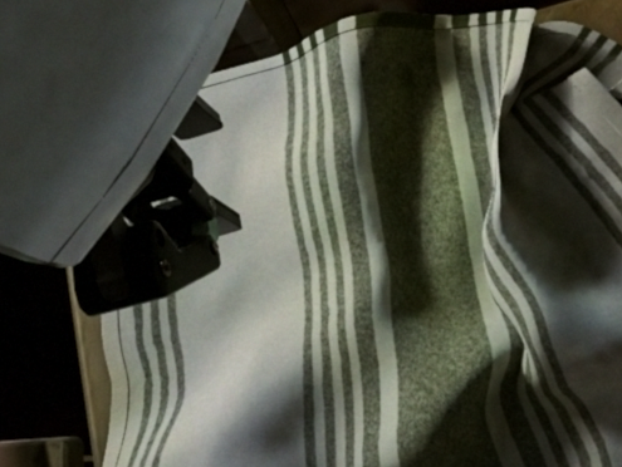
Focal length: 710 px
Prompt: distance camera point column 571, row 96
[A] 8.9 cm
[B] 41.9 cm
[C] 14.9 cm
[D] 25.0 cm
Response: [B]

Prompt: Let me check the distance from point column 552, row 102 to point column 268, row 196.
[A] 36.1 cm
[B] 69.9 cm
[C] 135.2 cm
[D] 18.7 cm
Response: [D]

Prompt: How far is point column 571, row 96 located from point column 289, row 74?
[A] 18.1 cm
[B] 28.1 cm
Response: [A]

